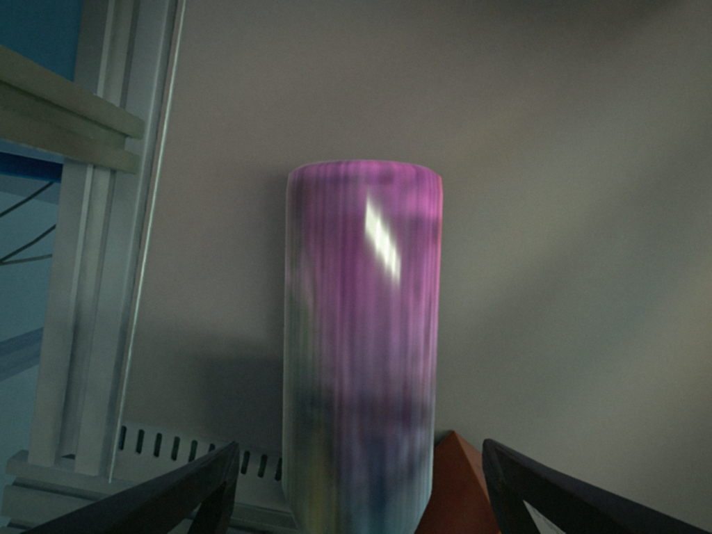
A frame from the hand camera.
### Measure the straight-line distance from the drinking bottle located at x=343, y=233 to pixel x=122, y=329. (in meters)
0.163 m

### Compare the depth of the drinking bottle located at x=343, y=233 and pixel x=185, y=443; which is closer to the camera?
the drinking bottle located at x=343, y=233

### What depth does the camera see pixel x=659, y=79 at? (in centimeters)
19.1 cm

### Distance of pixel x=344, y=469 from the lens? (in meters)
0.138 m

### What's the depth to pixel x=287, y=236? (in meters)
0.149 m

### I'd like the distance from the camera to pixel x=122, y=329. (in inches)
8.1 in

